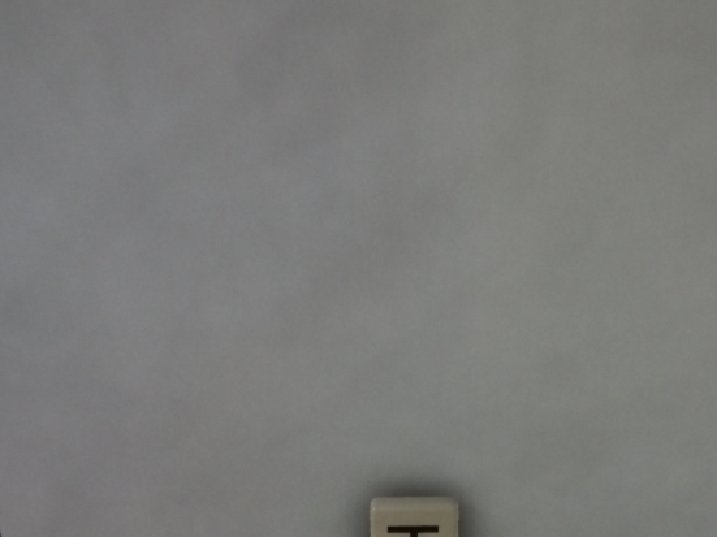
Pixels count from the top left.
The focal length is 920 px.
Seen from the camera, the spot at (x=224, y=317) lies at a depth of 18.5 cm.
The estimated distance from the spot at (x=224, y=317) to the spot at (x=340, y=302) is 2.3 cm.
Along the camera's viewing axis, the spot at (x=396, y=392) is 18.8 cm out.
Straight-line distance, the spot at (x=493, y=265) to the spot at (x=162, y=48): 7.3 cm.
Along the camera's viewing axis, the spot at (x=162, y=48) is 17.0 cm out.
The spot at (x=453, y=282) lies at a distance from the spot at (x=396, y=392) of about 2.6 cm.
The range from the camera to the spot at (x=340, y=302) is 18.2 cm.
